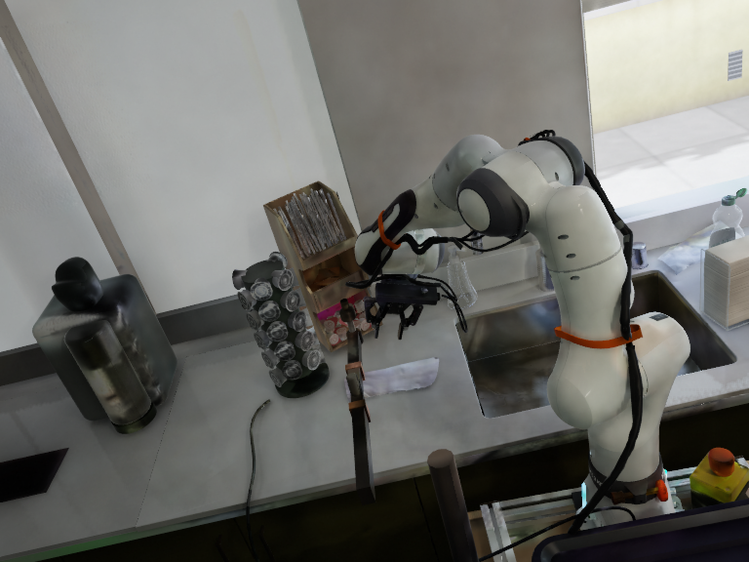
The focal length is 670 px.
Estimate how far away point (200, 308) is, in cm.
202.5
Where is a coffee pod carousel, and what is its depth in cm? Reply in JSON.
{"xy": [284, 351], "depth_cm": 163.8}
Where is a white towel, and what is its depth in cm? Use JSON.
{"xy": [412, 375], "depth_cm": 167.4}
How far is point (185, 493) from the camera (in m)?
1.52
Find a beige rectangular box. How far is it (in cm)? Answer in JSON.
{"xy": [718, 272], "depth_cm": 150.5}
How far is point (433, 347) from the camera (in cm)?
175.4
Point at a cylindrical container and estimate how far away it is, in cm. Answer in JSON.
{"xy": [102, 368], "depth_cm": 165.1}
